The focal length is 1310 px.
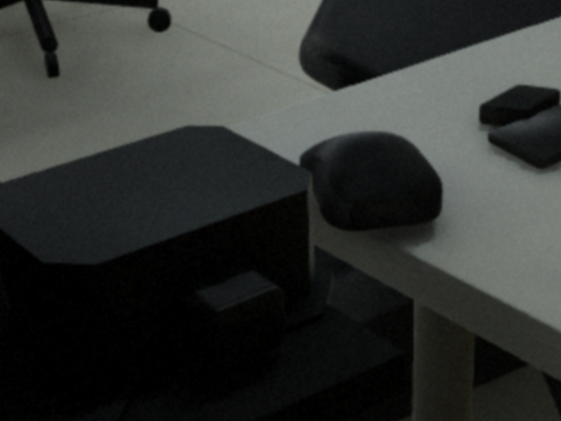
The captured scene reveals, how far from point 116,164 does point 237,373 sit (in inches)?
4.08

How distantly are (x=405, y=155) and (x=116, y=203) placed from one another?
22.9 cm

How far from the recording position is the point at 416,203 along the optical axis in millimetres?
659

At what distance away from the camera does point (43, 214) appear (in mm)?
478

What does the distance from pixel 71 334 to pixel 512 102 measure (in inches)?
16.12

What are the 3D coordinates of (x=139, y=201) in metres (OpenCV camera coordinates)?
(-0.052, -0.003, 0.485)

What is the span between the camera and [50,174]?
0.509m

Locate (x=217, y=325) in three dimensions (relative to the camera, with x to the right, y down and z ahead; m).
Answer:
(-0.022, 0.040, 0.452)

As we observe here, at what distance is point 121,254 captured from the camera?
0.448 metres

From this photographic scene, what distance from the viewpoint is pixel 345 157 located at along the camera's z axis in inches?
26.60

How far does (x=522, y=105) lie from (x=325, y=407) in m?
0.373

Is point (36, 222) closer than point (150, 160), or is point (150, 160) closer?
point (36, 222)

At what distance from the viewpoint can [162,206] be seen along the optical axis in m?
0.480

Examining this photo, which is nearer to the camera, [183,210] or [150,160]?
[183,210]

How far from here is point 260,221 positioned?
18.92 inches

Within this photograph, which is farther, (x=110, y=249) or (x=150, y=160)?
(x=150, y=160)

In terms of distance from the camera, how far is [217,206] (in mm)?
479

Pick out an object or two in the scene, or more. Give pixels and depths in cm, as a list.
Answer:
- mouse (341,166): 67.1 cm
- black slabs (513,109): 78.1 cm
